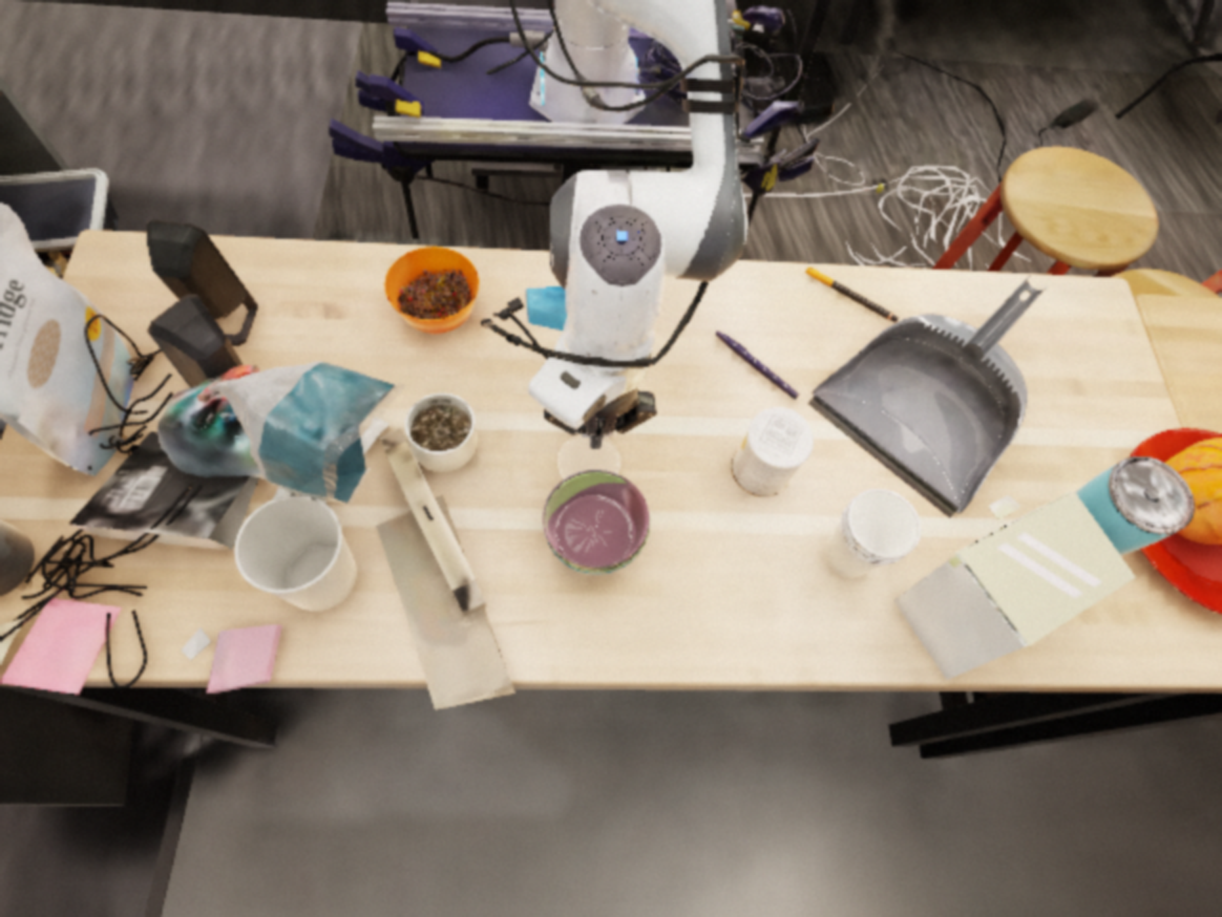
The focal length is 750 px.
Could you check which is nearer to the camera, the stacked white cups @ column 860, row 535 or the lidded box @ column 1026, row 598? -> The lidded box
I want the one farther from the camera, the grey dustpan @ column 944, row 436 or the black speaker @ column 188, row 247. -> The grey dustpan
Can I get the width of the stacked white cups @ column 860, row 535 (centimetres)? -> ~7.4 cm
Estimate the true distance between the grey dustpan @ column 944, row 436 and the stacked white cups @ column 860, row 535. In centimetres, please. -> ~20.2 cm
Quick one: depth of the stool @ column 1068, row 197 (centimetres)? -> ~164.3 cm
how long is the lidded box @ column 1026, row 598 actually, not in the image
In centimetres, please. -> ~22.0 cm
